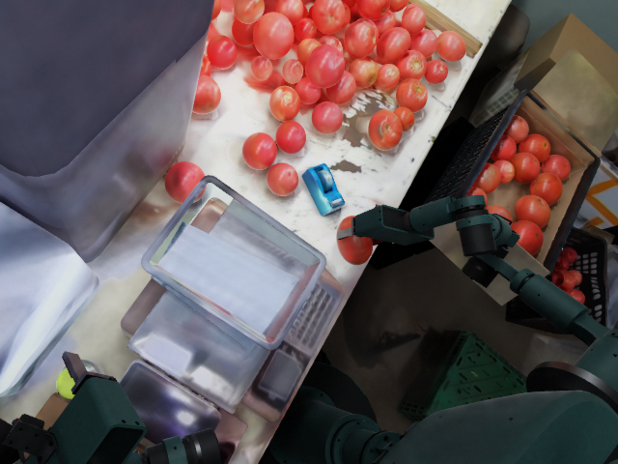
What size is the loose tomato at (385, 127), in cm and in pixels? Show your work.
Actual span ≈ 9.7 cm
Edge pixels: (385, 110), (385, 150)
Apparent span = 150 - 110 = 40 px
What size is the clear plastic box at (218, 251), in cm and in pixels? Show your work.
Actual span ≈ 27.6 cm
Edge pixels: (171, 217), (299, 311)
Apparent span = √((299 - 171)² + (311 - 217)²) = 159 px
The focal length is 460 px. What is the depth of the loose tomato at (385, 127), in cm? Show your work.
Depth = focal length × actual span / apparent span = 460 × 9.7 / 40 = 111.5 cm
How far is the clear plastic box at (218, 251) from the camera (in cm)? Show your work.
Depth = focal length × actual span / apparent span = 460 × 27.6 / 159 = 79.8 cm
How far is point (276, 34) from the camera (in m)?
1.018
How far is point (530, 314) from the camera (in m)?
2.018
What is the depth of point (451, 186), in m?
1.330
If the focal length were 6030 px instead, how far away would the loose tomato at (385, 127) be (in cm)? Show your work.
Depth = focal length × actual span / apparent span = 6030 × 9.7 / 40 = 1462.3 cm
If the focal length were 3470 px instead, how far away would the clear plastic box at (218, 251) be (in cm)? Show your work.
Depth = focal length × actual span / apparent span = 3470 × 27.6 / 159 = 602.3 cm
